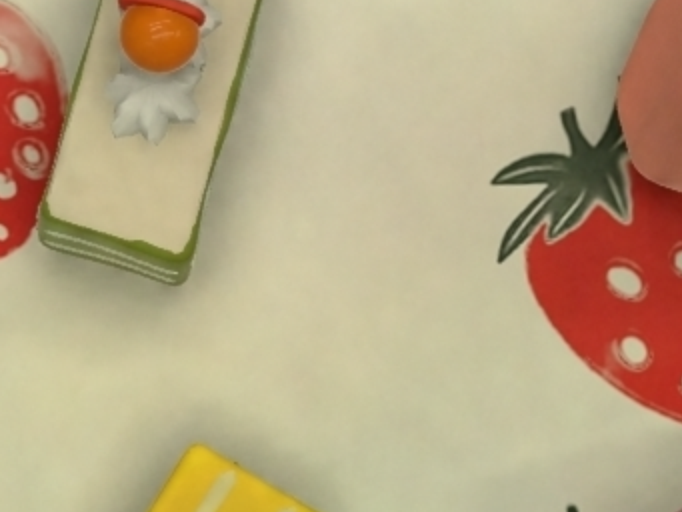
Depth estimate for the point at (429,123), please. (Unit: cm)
54.8 cm

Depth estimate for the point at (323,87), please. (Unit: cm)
54.8 cm

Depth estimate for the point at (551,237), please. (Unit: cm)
54.6 cm

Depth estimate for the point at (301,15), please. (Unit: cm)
55.0 cm

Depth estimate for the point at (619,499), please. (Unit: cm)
53.7 cm

